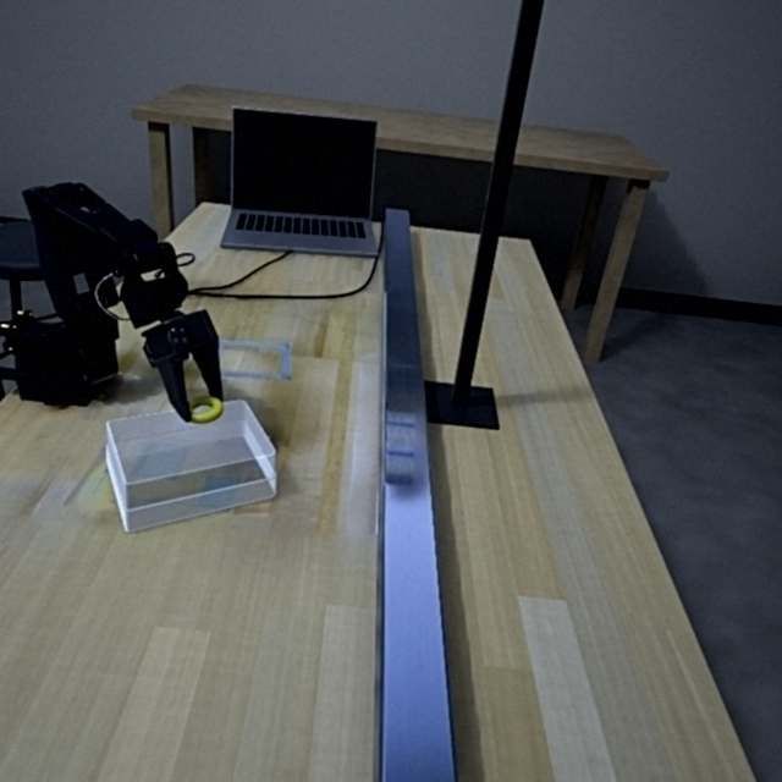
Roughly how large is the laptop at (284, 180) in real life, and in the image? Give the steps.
True span ≈ 30.5 cm
Edges: (231, 177), (373, 187)
Span in pixels = √((373 - 231)² + (187 - 177)²) = 142 px
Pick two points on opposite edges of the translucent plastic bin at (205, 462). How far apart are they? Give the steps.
True span ≈ 15.6 cm
Edges: (111, 478), (268, 440)
Span in pixels = √((268 - 111)² + (478 - 440)²) = 162 px
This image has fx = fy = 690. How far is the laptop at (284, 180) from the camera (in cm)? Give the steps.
Distance from the camera = focal length · true span / span in pixels = 690 · 30.5 / 142 = 148.2 cm
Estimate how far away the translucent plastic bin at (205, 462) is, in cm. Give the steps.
Distance from the camera = focal length · true span / span in pixels = 690 · 15.6 / 162 = 66.4 cm
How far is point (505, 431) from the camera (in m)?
0.87
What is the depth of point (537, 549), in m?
0.69
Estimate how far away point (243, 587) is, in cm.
60.9
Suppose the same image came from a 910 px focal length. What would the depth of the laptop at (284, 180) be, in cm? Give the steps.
Distance from the camera = focal length · true span / span in pixels = 910 · 30.5 / 142 = 195.5 cm
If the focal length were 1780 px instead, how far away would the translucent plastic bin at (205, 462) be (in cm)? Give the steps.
Distance from the camera = focal length · true span / span in pixels = 1780 · 15.6 / 162 = 171.4 cm
